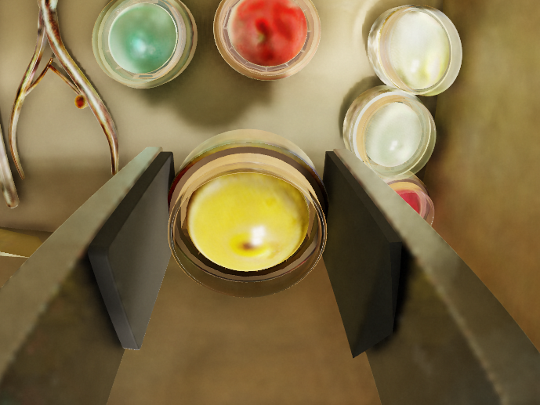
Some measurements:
[request] to reach the pale green pot at pixel <390, 128> the gripper should move how much each direction in its frame
[reply] 0.056 m right, 0.009 m up and 0.038 m forward.
[request] Given the gripper's current pointing direction, how far ahead of the fingertips is the mint green pot at pixel <150, 30>?
[reply] 0.037 m or so.
[request] The mint green pot at pixel <150, 30>: left or right of the hand?
[reply] Left, that's it.
